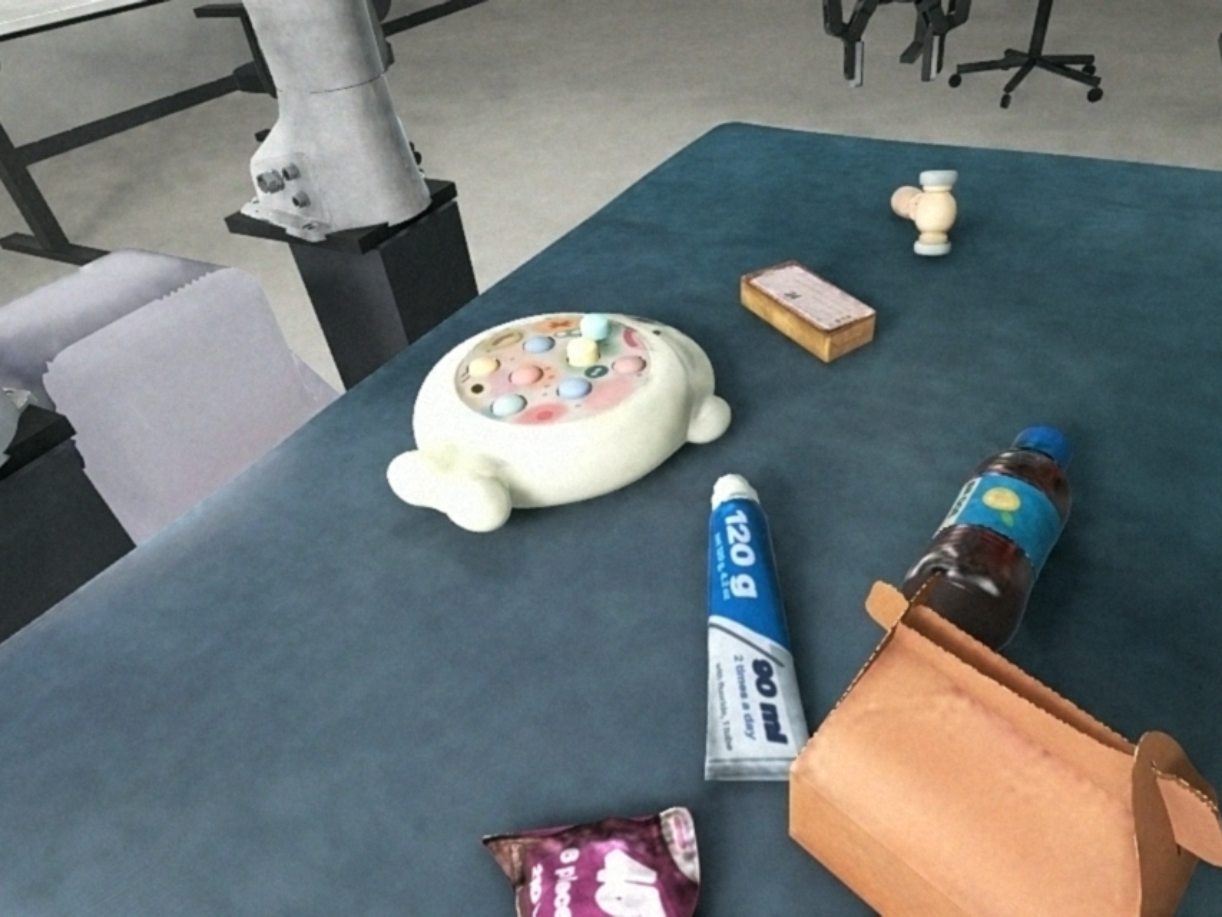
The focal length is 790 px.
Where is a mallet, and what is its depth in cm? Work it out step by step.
Pixel: (916, 204)
Edge pixels: (924, 171), (924, 254)
Apparent size = 254 − 171 = 83 px
True size ≈ 7.3 cm
Depth = focal length × true size / apparent size = 790 × 7.3 / 83 = 69.5 cm
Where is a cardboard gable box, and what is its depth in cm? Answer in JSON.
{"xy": [920, 754], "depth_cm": 28.1}
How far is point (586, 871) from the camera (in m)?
0.316
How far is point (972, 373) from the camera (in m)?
0.598
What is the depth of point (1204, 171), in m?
0.858
